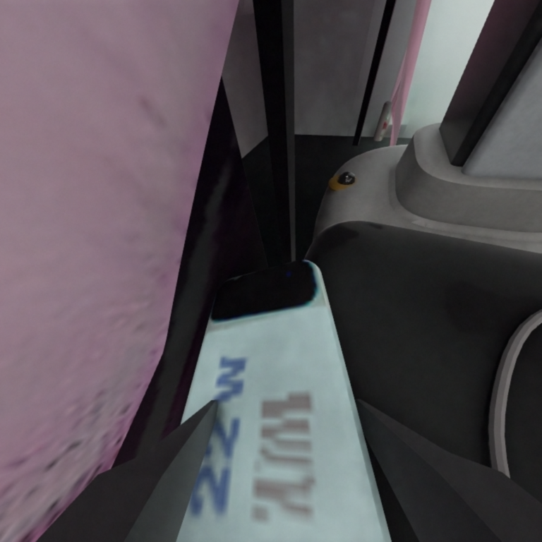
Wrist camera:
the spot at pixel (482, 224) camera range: 258 mm.
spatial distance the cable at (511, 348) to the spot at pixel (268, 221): 755 mm.
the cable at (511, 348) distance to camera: 69 mm.
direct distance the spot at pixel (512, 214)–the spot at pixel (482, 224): 28 mm.
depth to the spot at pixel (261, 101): 1176 mm.
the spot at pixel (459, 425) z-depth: 61 mm.
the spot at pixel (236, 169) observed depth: 93 mm.
